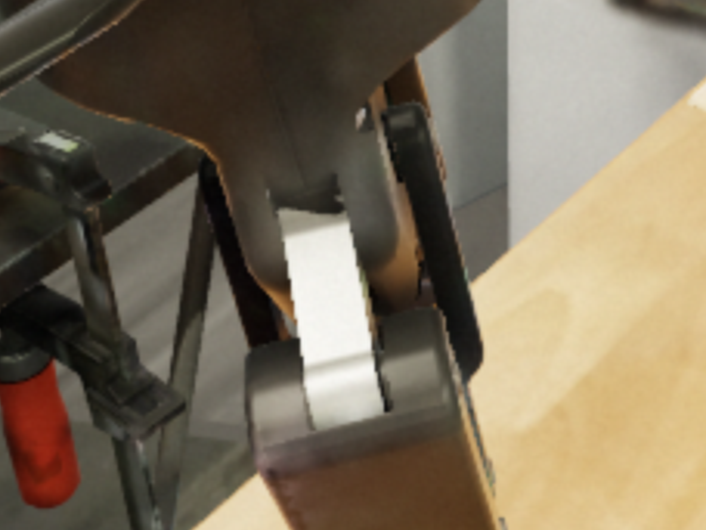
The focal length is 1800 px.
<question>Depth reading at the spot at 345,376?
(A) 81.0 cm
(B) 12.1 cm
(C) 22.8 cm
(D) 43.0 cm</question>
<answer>(C)</answer>
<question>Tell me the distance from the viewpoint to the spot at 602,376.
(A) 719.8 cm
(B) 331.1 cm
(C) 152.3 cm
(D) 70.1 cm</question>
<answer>(D)</answer>
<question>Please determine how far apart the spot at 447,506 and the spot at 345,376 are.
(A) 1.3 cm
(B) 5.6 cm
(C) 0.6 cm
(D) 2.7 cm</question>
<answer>(D)</answer>
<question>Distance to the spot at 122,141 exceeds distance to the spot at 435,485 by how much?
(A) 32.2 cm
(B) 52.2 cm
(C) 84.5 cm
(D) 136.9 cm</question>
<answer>(B)</answer>
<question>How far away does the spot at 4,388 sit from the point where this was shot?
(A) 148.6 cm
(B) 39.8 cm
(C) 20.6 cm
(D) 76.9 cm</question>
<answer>(D)</answer>
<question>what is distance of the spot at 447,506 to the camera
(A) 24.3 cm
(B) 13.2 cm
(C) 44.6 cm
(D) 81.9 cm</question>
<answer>(A)</answer>
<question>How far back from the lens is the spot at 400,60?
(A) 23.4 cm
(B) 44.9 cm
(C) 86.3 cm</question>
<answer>(A)</answer>
